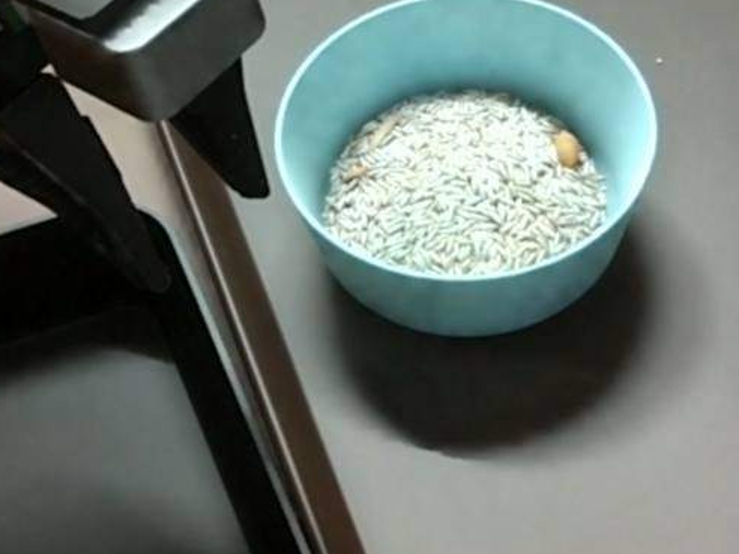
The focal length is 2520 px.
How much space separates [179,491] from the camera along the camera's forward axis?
76.8cm

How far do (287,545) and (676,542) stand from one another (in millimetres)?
118

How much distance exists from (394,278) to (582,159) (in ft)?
0.33

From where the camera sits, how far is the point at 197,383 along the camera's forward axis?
0.78 metres

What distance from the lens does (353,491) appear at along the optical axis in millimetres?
763

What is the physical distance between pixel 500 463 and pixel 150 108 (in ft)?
0.74

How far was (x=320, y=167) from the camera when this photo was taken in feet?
2.70

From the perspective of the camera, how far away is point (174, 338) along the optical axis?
0.80m

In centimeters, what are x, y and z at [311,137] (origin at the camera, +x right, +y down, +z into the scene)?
(-1.9, -4.5, 81.4)

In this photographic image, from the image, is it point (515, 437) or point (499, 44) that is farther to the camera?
point (499, 44)

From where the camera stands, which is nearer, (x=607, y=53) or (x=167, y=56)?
(x=167, y=56)

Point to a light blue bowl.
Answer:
(463,51)

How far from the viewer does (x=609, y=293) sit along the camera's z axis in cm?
80.3

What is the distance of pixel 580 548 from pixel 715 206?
13.8 cm

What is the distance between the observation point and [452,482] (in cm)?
76.3

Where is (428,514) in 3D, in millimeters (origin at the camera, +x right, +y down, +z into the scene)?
(18, 71, 757)

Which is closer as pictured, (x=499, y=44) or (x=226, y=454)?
(x=226, y=454)

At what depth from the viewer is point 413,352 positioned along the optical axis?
0.79 meters
